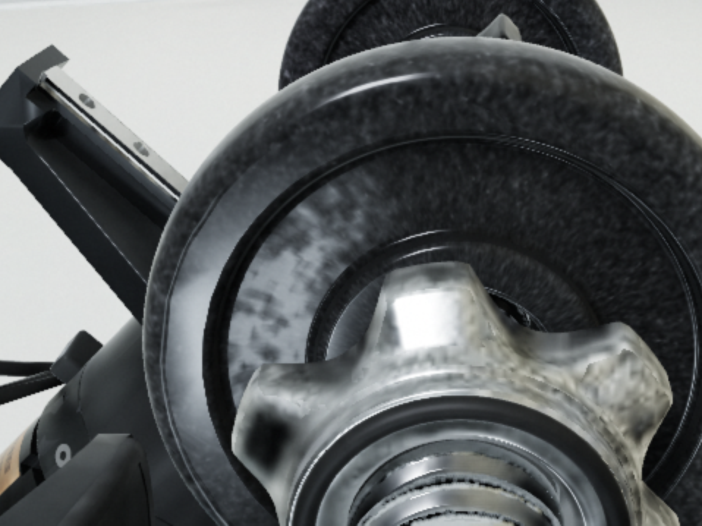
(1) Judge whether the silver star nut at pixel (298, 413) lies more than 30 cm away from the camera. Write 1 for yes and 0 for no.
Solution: 0
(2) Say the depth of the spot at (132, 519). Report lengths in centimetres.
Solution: 11.5 cm
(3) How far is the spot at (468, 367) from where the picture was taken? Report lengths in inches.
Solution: 4.6 in
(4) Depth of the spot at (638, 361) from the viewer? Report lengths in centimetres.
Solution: 12.1 cm
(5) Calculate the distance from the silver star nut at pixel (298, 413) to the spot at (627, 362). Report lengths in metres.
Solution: 0.037 m
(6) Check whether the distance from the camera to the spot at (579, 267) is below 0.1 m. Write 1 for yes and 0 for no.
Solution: 0
